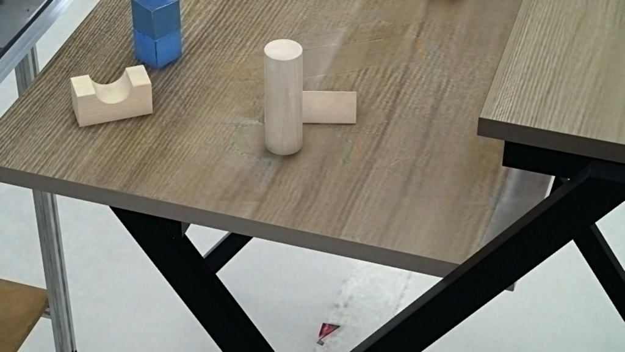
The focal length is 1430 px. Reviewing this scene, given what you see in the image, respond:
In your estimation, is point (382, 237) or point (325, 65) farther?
point (325, 65)

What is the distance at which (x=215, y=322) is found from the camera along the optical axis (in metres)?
1.142

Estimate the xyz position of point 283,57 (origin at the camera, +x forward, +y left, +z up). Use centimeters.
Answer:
(107.2, 2.2, 8.9)

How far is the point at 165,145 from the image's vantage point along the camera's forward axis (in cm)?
113.6

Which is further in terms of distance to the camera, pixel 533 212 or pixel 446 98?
pixel 446 98

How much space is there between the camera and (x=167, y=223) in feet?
3.592

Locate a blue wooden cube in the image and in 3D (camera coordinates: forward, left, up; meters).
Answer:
[163, 52], at (1.216, 0.127, 0.105)

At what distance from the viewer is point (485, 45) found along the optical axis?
1.254 metres

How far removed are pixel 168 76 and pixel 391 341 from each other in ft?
1.028

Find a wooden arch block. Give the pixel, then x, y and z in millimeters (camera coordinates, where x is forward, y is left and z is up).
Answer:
(129, 88), at (1154, 148, 71)

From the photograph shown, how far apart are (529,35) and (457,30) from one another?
251 mm

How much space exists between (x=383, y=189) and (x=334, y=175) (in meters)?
0.042

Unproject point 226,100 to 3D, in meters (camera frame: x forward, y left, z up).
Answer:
(1.185, 0.072, 0.063)

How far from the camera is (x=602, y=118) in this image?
3.100ft

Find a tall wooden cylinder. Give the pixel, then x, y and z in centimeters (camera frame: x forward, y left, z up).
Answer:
(277,139), at (111.6, 2.7, 2.9)

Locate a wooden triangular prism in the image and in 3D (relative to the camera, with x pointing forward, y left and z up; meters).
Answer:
(344, 112), at (1.157, -0.026, 0.051)

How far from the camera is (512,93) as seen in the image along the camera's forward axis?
0.967 metres

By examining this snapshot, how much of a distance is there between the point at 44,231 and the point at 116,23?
512 millimetres

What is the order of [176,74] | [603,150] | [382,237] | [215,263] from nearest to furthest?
[603,150] → [382,237] → [176,74] → [215,263]

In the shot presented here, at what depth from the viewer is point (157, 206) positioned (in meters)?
1.085

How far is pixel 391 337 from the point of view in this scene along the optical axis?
1061 millimetres
